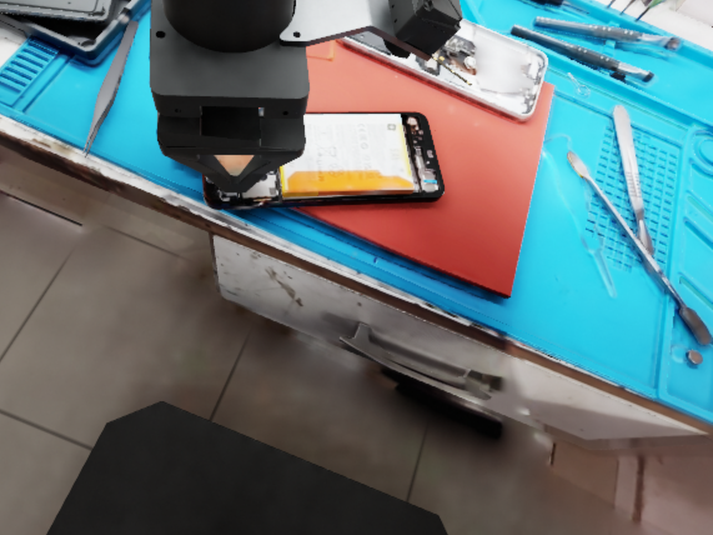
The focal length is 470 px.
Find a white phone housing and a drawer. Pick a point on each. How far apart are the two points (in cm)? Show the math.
White phone housing: at (516, 79), depth ≈ 38.1 cm
Drawer: at (601, 426), depth ≈ 39.3 cm
Offset in the image plane ≈ 29.4 cm
Depth offset = 39.3 − 38.1 = 1.2 cm
Straight-line distance = √(offset in the image plane² + depth offset²) = √(29.4² + 1.2²) = 29.4 cm
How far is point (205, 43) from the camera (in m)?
0.195
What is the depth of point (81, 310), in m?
1.041
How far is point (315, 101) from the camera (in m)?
0.346
